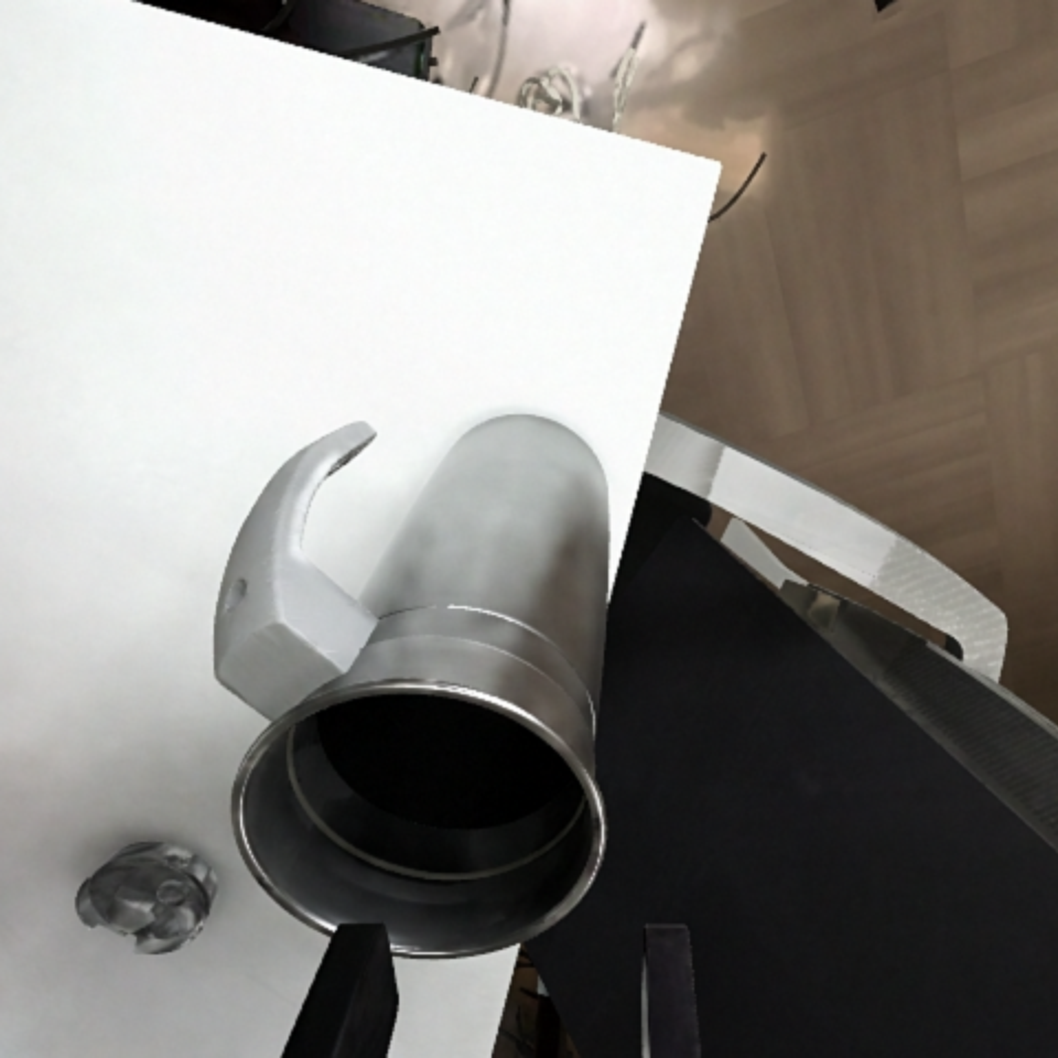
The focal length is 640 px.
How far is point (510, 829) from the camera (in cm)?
18.7
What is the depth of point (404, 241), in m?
0.306
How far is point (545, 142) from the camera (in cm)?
29.2
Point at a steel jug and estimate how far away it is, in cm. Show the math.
Position in the image: (448, 825)
Edges: (412, 505), (412, 958)
Size in pixels = 958 - 505 = 453 px
True size ≈ 13.6 cm
Depth = focal length · true size / size in pixels = 640 · 13.6 / 453 = 19.2 cm
